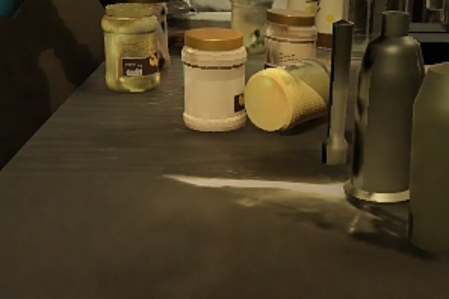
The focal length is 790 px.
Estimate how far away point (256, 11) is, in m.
1.763
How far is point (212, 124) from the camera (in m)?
1.222
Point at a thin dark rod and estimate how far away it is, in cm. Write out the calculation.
Position in the image: (337, 141)
Opposite edges: (333, 164), (341, 19)
Apparent span = √((341 - 333)² + (164 - 19)²) = 145 px
True span ≈ 19.6 cm
Distance = focal length × true span / apparent span = 790 × 19.6 / 145 = 106.8 cm
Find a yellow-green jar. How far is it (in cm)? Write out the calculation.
Position in the image: (127, 65)
Opposite edges: (129, 3), (131, 93)
Apparent span = √((131 - 129)² + (93 - 3)²) = 90 px
True span ≈ 17.6 cm
Distance = focal length × true span / apparent span = 790 × 17.6 / 90 = 154.5 cm
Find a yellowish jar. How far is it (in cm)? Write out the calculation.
Position in the image: (297, 82)
Opposite edges: (281, 66), (297, 123)
Apparent span = √((297 - 281)² + (123 - 66)²) = 59 px
True span ≈ 9.1 cm
Distance = focal length × true span / apparent span = 790 × 9.1 / 59 = 121.8 cm
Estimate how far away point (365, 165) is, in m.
0.965
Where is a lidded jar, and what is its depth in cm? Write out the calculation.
Position in the image: (213, 107)
Opposite edges: (213, 57), (213, 132)
Apparent span = 132 - 57 = 75 px
True span ≈ 11.6 cm
Distance = focal length × true span / apparent span = 790 × 11.6 / 75 = 122.2 cm
